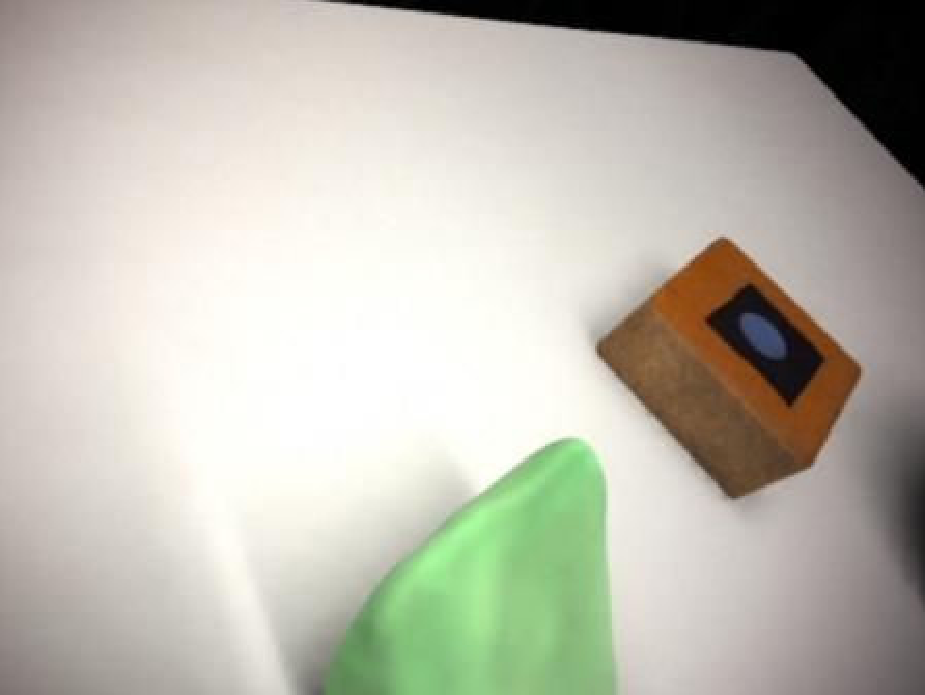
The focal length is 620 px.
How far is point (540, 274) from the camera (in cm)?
29.9
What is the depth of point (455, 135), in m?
0.33
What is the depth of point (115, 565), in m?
0.17
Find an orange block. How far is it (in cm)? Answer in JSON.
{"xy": [710, 322], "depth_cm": 26.2}
